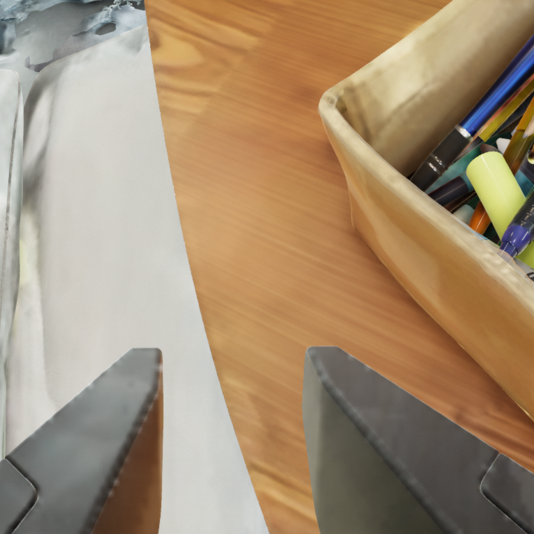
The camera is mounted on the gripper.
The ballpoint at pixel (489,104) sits 30 centimeters from the gripper's fingertips.
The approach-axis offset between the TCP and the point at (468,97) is 30 centimeters.
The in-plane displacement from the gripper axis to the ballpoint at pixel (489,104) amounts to 13 centimeters to the right and 2 centimeters down.
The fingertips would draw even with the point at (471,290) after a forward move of 18 centimeters.
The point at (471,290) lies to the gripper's right.
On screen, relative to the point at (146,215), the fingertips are lower.
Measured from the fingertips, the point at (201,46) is 41 centimeters away.
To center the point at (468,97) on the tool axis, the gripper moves 13 centimeters to the right and 2 centimeters down.
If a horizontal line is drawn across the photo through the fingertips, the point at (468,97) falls above it.
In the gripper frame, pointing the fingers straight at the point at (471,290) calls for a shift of 10 centimeters to the right and 7 centimeters down.
